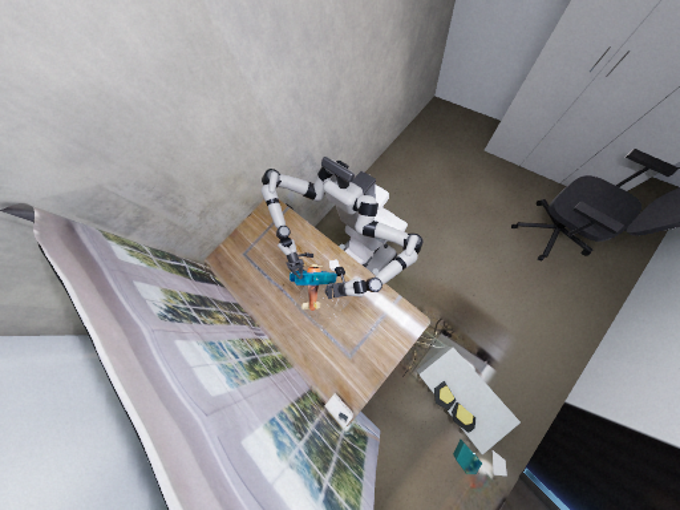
In this photo, of the white rectangular box at (x=345, y=415) and point (x=501, y=453), the more distant one is point (x=501, y=453).
Of point (x=39, y=456) and point (x=575, y=462), the camera is farther from point (x=575, y=462).
Out of point (x=77, y=341) and point (x=438, y=452), the one further from the camera is point (x=438, y=452).
